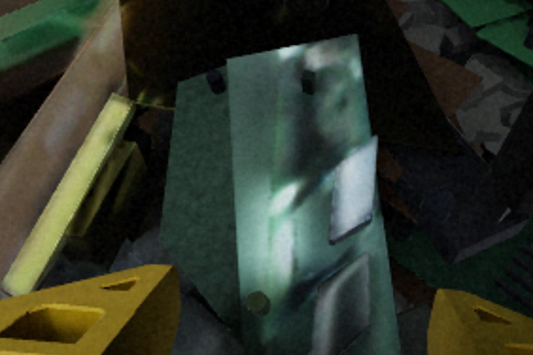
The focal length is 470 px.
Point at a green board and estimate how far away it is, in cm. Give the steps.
Location: (314, 221)
Endpoints: (191, 281), (389, 256)
Size in pixels = sqrt((389 - 191)^2 + (281 - 256)^2) = 200 px
Actual size ≈ 5.9 cm
Distance = focal length * actual size / size in pixels = 470 * 5.9 / 200 = 13.9 cm
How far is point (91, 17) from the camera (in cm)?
25.4
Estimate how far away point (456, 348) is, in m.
0.075
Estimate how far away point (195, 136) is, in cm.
16.6
